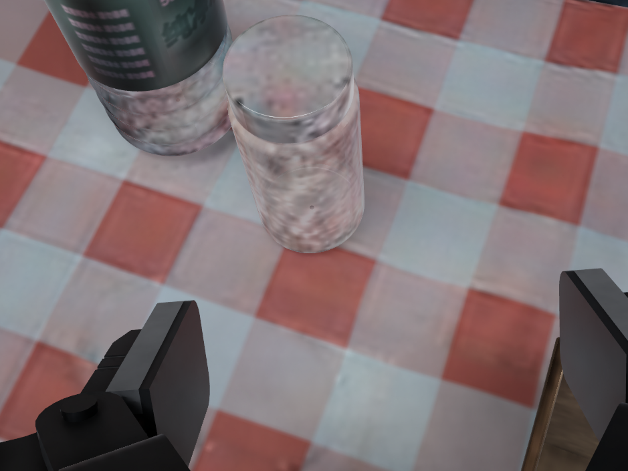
Operator: Between point [138, 456] and point [7, 411], which is at greater depth?
Robot: Point [7, 411]
Operator: Between point [519, 257] and point [99, 413], which is at greater depth?
Robot: Point [519, 257]
Operator: Between point [145, 335] and point [489, 411], which is at greater depth?
Robot: Point [489, 411]
Operator: Tell me how far into the scene point [187, 65] sits, measured from the camera. Report lengths in cm.
Robot: 31.9 cm
Operator: What's the 3D distance point [99, 413] to point [138, 456] (cm)?
Robot: 2.3 cm
